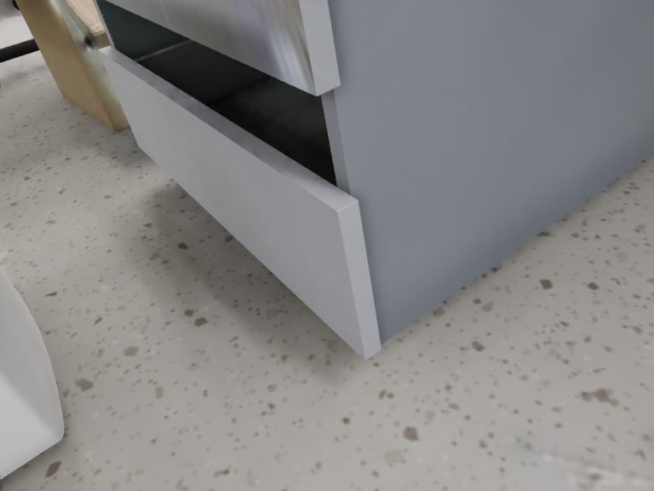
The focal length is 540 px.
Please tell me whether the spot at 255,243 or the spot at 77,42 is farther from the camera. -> the spot at 77,42
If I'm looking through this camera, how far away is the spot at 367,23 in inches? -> around 13.4 in
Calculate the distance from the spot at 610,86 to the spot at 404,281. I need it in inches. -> around 11.7 in
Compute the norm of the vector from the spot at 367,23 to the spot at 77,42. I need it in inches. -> around 35.3 in
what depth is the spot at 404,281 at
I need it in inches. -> around 19.2 in
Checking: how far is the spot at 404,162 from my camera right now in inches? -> around 16.5 in
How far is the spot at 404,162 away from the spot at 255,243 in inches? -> around 9.5 in
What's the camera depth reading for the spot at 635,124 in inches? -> around 24.2 in
